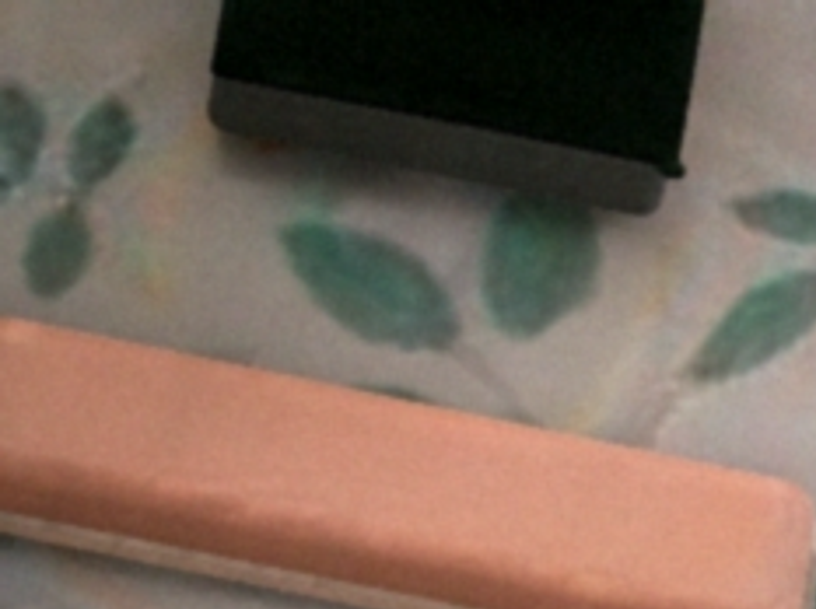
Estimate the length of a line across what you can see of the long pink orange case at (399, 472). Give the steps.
Real size ≈ 4.4 cm
Opposite edges: (375, 587), (414, 403)
Size in pixels = sqrt((414 - 375)^2 + (587 - 403)^2) = 188 px
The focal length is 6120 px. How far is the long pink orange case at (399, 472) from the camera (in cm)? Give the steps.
Distance from the camera = focal length * real size / size in pixels = 6120 * 4.4 / 188 = 143.2 cm
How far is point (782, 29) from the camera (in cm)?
150.2
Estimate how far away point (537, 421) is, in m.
1.435
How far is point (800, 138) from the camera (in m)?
1.487
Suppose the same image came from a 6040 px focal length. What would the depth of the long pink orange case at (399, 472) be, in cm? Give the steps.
Distance from the camera = focal length * real size / size in pixels = 6040 * 4.4 / 188 = 141.4 cm
